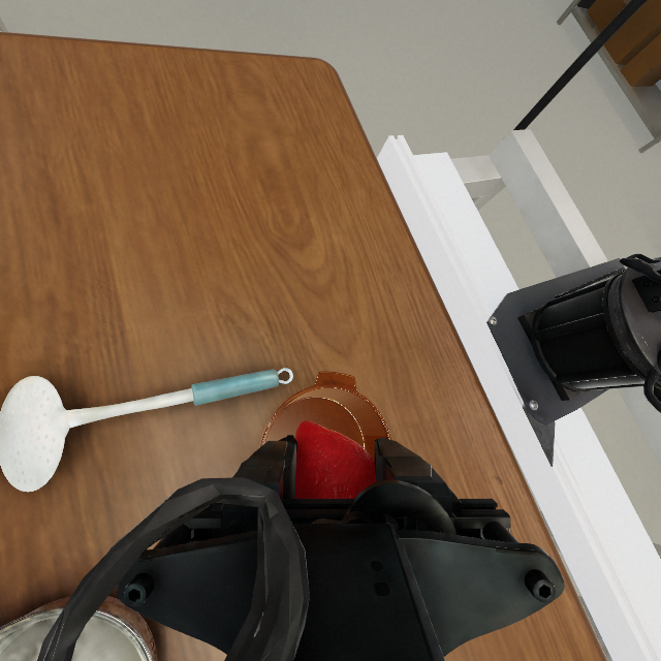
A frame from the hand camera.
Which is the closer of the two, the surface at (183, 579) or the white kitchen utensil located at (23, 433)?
surface at (183, 579)

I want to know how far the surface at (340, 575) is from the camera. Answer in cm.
5.6

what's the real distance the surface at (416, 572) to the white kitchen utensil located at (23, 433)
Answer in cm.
19.9

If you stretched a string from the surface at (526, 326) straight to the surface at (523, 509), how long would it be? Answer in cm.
16.1

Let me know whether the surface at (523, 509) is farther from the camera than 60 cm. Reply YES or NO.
NO

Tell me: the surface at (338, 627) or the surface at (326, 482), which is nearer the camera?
surface at (338, 627)

